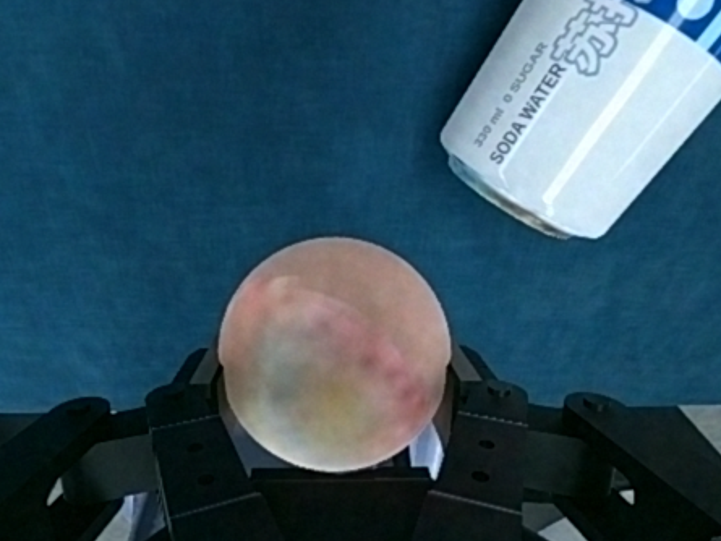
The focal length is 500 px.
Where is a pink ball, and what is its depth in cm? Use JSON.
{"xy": [362, 366], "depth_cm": 10.9}
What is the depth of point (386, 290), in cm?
11.6
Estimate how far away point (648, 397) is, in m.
0.280
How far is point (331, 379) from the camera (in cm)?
10.9
